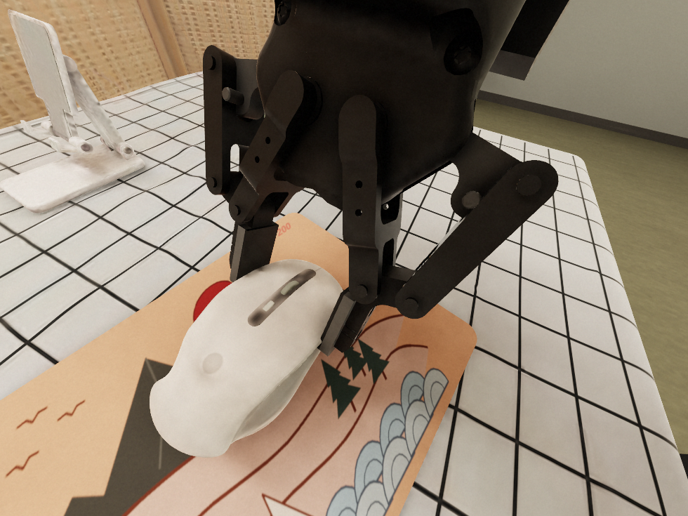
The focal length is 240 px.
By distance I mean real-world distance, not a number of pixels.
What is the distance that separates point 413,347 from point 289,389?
0.335ft

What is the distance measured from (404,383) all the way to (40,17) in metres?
0.930

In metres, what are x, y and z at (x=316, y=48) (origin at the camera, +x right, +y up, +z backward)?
(-0.009, 0.068, -0.078)

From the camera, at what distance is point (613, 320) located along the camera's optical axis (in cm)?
20.9

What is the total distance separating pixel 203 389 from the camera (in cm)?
8.9

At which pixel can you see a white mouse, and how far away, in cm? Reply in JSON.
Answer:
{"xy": [249, 327], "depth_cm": 10.3}

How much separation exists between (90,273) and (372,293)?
0.238 meters

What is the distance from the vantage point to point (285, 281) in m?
0.124

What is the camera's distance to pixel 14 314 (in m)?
0.165

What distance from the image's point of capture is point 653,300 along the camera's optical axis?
116.7cm

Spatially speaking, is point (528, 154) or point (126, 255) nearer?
point (126, 255)

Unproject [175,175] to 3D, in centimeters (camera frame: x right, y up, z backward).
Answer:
(-19.8, 9.6, -27.8)

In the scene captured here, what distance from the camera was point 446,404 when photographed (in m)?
0.154

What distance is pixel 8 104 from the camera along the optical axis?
18.65 inches

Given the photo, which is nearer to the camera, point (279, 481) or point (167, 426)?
point (167, 426)

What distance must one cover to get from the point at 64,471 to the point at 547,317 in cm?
33.4

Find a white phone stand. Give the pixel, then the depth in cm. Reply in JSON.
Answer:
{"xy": [111, 163], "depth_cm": 26.7}

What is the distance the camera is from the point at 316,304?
12.0 centimetres

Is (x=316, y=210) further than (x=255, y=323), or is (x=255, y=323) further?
(x=316, y=210)
